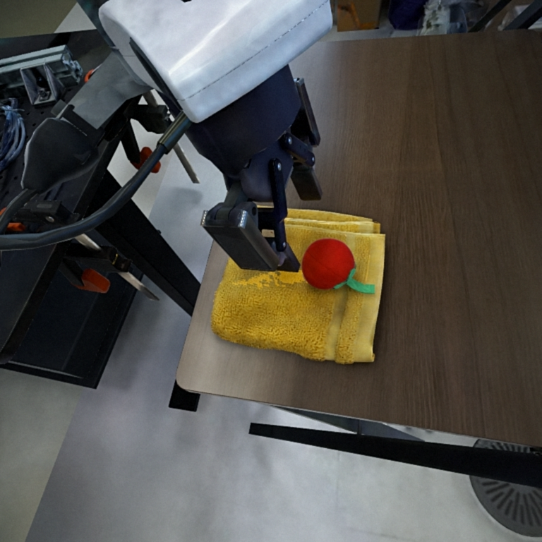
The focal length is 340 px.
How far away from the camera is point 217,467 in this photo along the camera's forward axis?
949 mm

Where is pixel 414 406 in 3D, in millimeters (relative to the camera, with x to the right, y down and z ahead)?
(136, 128, 316)

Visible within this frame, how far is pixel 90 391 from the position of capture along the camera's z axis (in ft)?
3.63

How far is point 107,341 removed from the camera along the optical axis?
1.00 m

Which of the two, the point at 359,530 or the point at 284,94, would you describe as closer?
the point at 284,94

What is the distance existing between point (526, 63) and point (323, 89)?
1.008 feet

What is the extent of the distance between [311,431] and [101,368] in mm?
635

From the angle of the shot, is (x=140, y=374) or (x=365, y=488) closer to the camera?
(x=365, y=488)

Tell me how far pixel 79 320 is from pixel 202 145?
903 mm

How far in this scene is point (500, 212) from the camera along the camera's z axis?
0.40 m

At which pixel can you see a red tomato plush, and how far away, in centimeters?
(318, 265), 32.5 centimeters

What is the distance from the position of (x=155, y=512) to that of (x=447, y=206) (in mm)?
1046

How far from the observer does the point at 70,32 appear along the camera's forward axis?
0.63 meters

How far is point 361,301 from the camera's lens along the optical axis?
0.35 metres

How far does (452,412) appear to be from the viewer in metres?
0.31

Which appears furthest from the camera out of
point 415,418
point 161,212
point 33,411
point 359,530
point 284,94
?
point 161,212

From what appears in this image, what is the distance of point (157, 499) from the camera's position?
0.94 meters

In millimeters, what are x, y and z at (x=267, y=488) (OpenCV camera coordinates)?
(-11, 590, 908)
